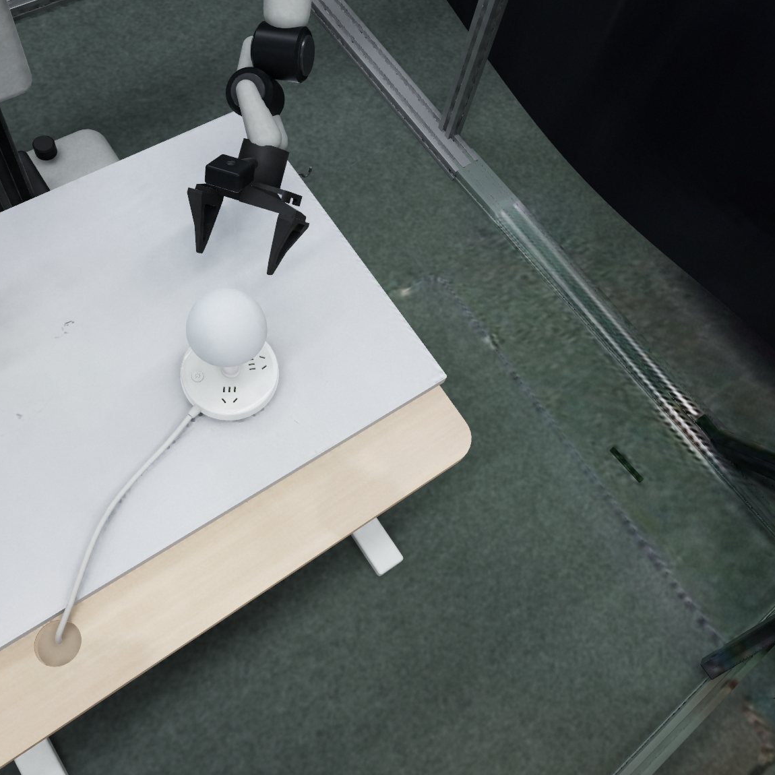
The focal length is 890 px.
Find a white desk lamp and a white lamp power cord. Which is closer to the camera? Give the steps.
White desk lamp: pixel (240, 356), depth ≈ 95.7 cm
White lamp power cord: pixel (157, 454), depth ≈ 106.1 cm
Comparison: 95.7 < 106.1
Answer: white desk lamp
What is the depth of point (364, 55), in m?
2.143
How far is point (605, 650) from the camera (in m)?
1.694
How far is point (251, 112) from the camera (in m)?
1.020
